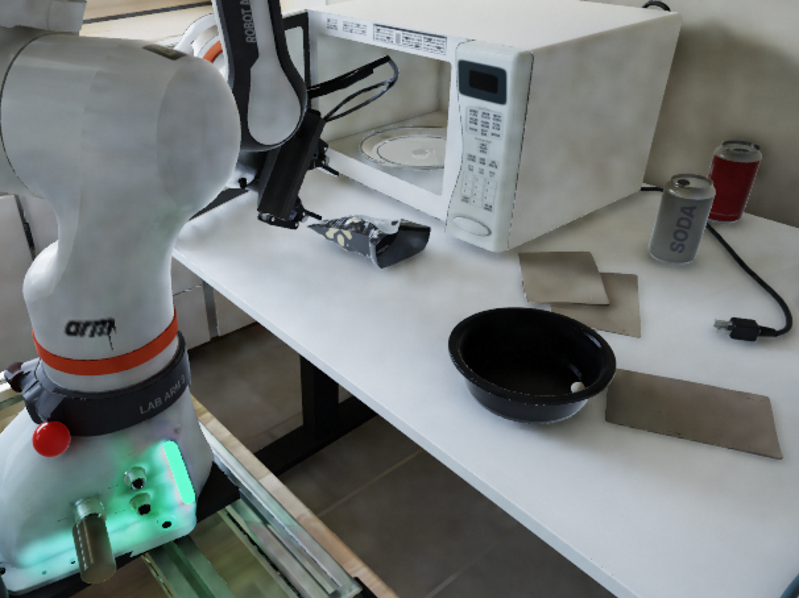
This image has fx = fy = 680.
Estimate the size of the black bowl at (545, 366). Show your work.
True size ≈ 17.3 cm
Edge pixels: (454, 365), (617, 365)
Size in pixels = 617 − 454 = 163 px
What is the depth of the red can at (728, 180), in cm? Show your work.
True size ≈ 13.3 cm
Edge pixels: (715, 222), (742, 141)
Size in pixels = √((742 − 715)² + (222 − 141)²) = 85 px
Depth = focal length × true size ÷ size in pixels = 680 × 13.3 ÷ 85 = 106.4 cm
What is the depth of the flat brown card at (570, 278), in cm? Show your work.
True size ≈ 11.0 cm
Edge pixels: (522, 278), (601, 278)
Size in pixels = 601 − 522 = 79 px
Depth = focal length × true size ÷ size in pixels = 680 × 11.0 ÷ 79 = 94.7 cm
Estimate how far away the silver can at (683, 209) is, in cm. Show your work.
True size ≈ 13.3 cm
Edge pixels: (668, 263), (694, 174)
Size in pixels = √((694 − 668)² + (263 − 174)²) = 93 px
Depth = focal length × true size ÷ size in pixels = 680 × 13.3 ÷ 93 = 97.2 cm
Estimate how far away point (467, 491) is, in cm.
163.5
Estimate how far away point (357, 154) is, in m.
1.311
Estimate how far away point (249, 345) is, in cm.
218.2
